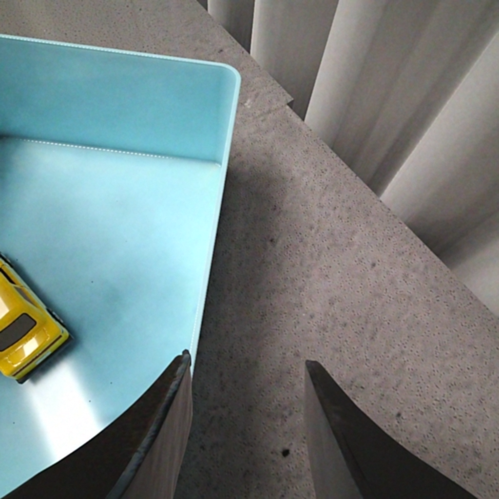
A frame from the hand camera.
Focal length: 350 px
fingertip proximity winner the surface at (485, 431) vs the surface at (158, 345): the surface at (158, 345)
wrist-cam end effector alignment to the surface at (481, 455): right 162 mm and down 132 mm
